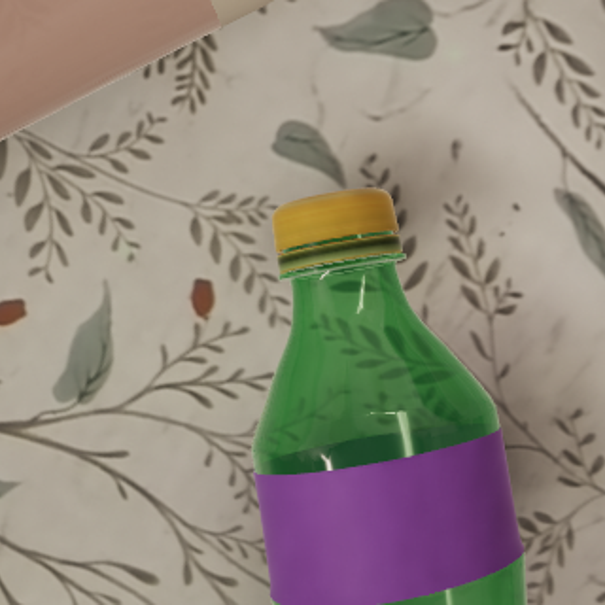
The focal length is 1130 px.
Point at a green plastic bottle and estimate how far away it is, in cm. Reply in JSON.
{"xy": [367, 435], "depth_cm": 24.4}
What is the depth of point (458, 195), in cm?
30.7
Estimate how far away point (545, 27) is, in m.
0.311
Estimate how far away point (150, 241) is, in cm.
29.9
